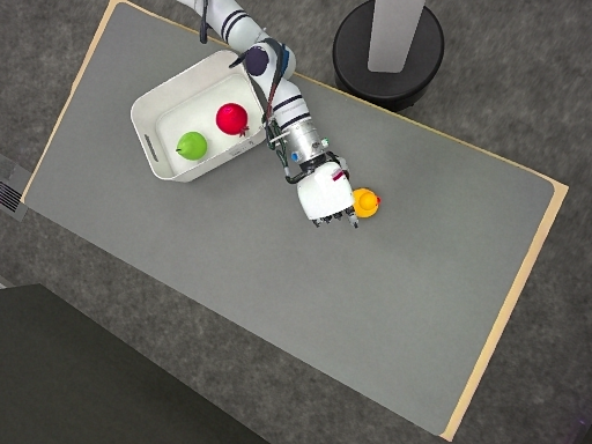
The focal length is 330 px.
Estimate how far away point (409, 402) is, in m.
0.74
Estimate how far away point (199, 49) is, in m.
0.86
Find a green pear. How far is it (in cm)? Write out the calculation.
Pixel: (195, 148)
Endpoints: (182, 136), (202, 157)
Span in pixels = √((202 - 182)² + (157 - 136)²) = 29 px
Physical span ≈ 6.5 cm
Depth = focal length × physical span / span in pixels = 330 × 6.5 / 29 = 74.0 cm
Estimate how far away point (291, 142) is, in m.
0.57
